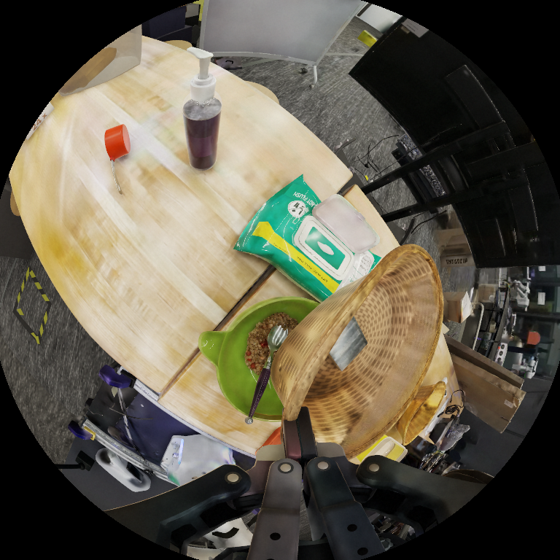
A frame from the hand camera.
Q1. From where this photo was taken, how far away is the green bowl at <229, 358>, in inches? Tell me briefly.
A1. Maybe 11.0 inches.

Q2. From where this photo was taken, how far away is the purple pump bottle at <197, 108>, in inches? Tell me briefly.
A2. Maybe 5.8 inches.

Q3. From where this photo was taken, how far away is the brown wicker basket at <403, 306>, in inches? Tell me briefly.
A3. Maybe 8.5 inches.

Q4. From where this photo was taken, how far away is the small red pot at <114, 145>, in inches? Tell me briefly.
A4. Maybe 7.6 inches.

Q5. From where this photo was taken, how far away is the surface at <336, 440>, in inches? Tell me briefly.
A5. Maybe 4.9 inches.

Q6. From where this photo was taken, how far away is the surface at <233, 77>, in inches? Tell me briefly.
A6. Maybe 11.6 inches.

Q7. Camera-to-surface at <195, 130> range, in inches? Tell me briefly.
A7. The surface at <195, 130> sits about 7.1 inches away.

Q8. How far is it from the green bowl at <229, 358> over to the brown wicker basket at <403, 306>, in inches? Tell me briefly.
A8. Somewhere around 10.0 inches.

